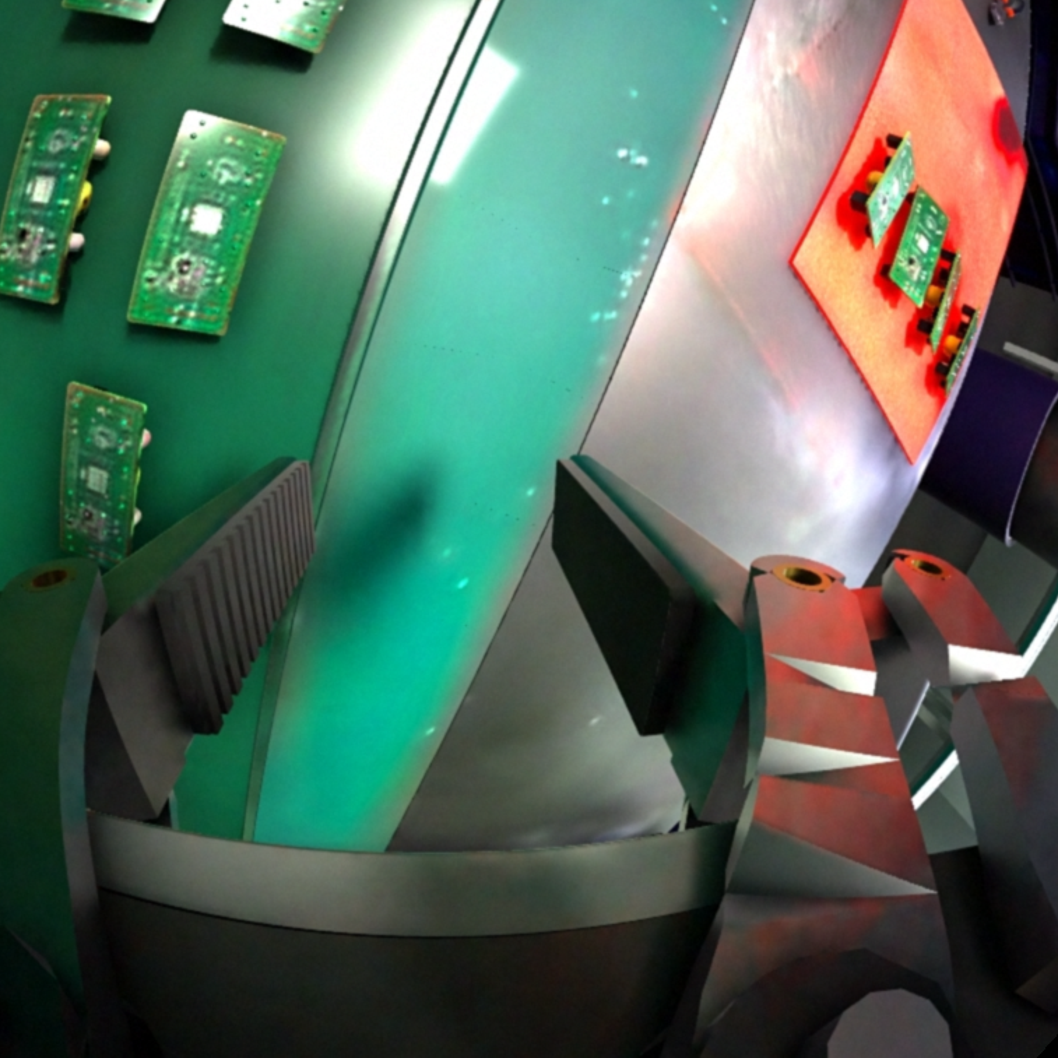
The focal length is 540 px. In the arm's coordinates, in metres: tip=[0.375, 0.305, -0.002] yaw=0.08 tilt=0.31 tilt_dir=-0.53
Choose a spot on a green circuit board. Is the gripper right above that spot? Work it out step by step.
Green circuit board: at (951, 344)
Spot straight below the gripper: (390, 419)
Gap right in the image ≈ 0.319 m
Gap up in the image ≈ 0.043 m
Image right, in the arm's axes = (cos(yaw), sin(yaw)) = (cos(0.08), sin(0.08)) = (0.997, 0.080)
Image up, in the arm's axes = (-sin(yaw), cos(yaw)) = (-0.080, 0.997)
Move = gap right · image right + gap up · image up = 0.319 · (0.997, 0.080) + 0.043 · (-0.080, 0.997) = (0.315, 0.068) m
New position = tip + move = (0.375, 0.305) + (0.315, 0.068) = (0.690, 0.373) m
Length of the move = √(0.315² + 0.068²) = 0.322 m
Lined up (within 0.02 m)? 0.322 ≥ 0.02, so no
